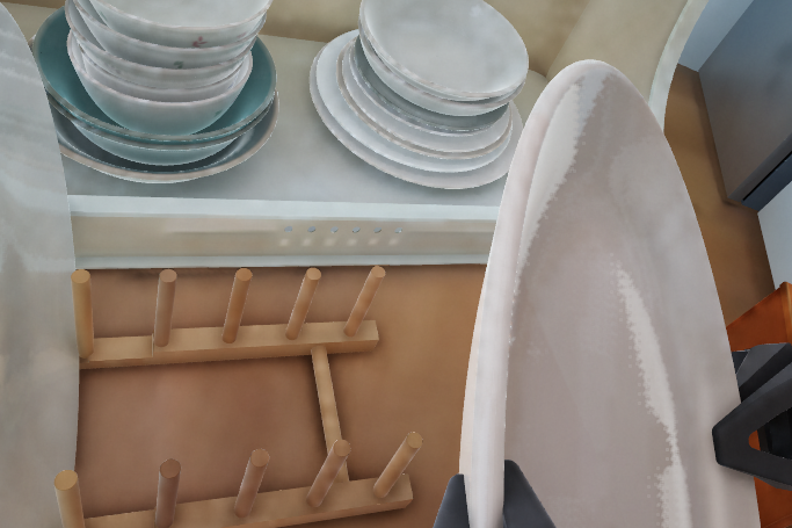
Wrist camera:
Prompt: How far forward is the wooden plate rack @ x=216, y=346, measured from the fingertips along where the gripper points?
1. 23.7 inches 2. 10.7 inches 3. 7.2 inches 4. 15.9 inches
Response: 2. 10.7 inches

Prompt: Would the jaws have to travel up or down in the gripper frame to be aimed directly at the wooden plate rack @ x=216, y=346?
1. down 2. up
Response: 1. down

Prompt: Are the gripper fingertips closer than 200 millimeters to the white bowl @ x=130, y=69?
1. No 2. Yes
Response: 1. No

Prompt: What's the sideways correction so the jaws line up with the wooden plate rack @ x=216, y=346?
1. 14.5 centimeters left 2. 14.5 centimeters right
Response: 1. 14.5 centimeters left

